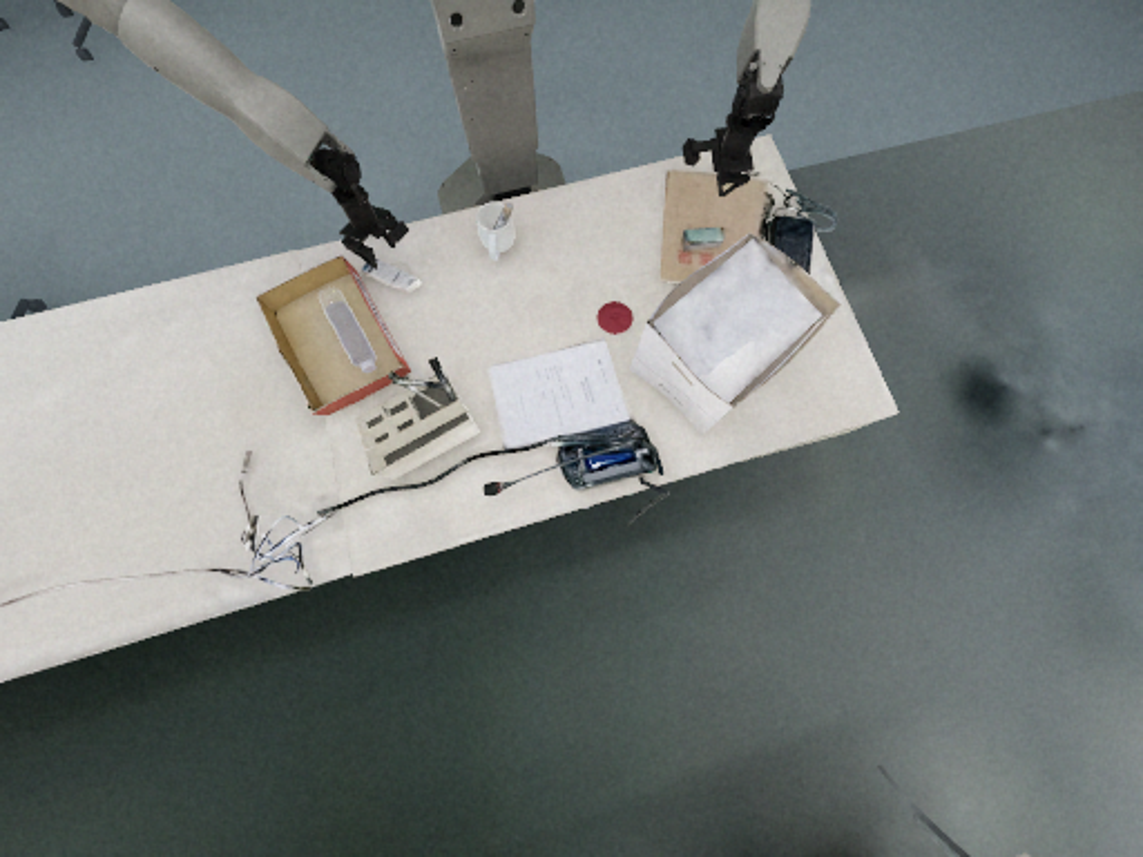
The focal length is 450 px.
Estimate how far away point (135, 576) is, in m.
0.954
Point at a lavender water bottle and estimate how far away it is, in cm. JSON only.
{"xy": [353, 335], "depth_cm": 103.6}
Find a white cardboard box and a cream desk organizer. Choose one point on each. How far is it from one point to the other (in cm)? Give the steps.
White cardboard box: at (708, 405), depth ≈ 90.1 cm
Cream desk organizer: at (436, 429), depth ≈ 104.3 cm
Gap across the image ≈ 59.4 cm
Depth gap = 104.3 - 90.1 = 14.2 cm
Straight-line distance = sqrt(gap across the image^2 + depth gap^2) = sqrt(59.4^2 + 14.2^2) = 61.1 cm
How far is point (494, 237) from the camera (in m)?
1.071
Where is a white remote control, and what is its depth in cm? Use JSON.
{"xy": [389, 273], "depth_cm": 111.9}
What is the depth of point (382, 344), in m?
1.095
